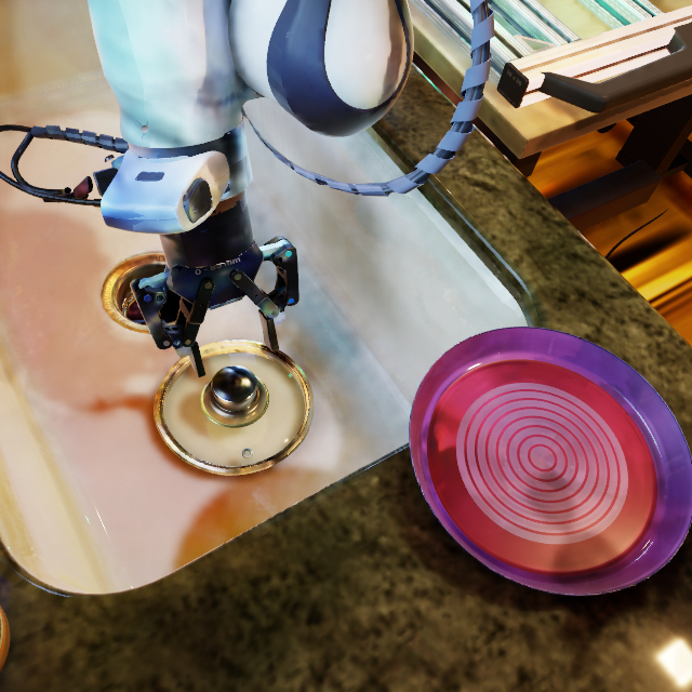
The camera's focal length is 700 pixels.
(1) Camera distance of the purple bowl near (560, 451)? Give it in inches.
Solution: 18.3
(2) What is the Euclidean distance between the point at (483, 409) and the point at (197, 41)? Give it in inches.
Solution: 12.1
(3) distance camera the round disc near (212, 409)
Give it in inches.
Solution: 26.4
(4) Okay, the point at (254, 8) versus the point at (25, 224): which one's closer to the camera?
Solution: point at (254, 8)
(5) What's the camera's distance to the point at (266, 104)? Give it in inches.
Solution: 30.4
(6) Determine whether the point at (620, 531) is positioned at a distance of less than 30 inches from the camera.
Solution: Yes
